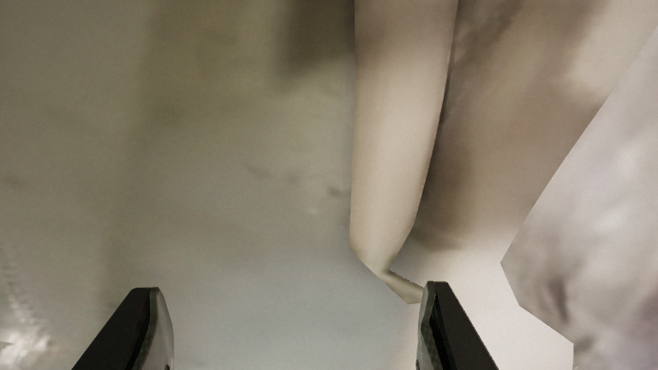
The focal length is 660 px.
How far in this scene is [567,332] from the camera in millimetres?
118

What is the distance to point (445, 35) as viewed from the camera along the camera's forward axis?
13.0cm

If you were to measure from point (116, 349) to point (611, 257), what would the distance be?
7.2 cm

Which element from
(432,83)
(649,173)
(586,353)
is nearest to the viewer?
(649,173)

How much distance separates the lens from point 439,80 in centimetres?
13.6

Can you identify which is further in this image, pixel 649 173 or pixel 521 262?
pixel 521 262

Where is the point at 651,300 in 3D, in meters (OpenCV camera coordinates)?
(0.045, 0.016, 0.092)

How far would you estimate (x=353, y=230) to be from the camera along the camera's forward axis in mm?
155

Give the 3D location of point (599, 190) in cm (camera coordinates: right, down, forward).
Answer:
(4.0, 0.1, 9.8)

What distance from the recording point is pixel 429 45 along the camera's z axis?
0.131 m

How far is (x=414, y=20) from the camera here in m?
0.127

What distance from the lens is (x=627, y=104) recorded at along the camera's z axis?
0.094 meters

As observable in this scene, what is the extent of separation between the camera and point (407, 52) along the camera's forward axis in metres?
0.131

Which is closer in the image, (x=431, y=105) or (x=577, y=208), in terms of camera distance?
(x=577, y=208)

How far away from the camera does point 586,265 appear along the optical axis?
0.103m

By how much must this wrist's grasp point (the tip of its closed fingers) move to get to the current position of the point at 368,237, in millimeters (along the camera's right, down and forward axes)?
(15, -10, 49)

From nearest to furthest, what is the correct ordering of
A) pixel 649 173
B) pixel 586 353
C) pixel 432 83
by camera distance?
1. pixel 649 173
2. pixel 586 353
3. pixel 432 83

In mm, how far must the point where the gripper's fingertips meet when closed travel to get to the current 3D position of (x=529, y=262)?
43

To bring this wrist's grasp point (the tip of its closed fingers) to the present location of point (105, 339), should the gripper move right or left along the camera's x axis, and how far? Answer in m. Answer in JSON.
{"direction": "left", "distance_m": 0.026}

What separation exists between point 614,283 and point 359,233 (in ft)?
0.224

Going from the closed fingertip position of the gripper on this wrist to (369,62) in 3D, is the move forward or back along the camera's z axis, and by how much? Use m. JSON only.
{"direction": "forward", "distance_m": 0.023}

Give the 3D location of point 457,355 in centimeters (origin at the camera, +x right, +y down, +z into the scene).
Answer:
(1.7, 2.3, 8.7)

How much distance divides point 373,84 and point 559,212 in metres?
0.047

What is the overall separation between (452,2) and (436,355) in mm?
70

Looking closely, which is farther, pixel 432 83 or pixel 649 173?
pixel 432 83

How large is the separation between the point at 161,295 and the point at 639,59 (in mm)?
80

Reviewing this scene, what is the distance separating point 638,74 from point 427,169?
6.2cm
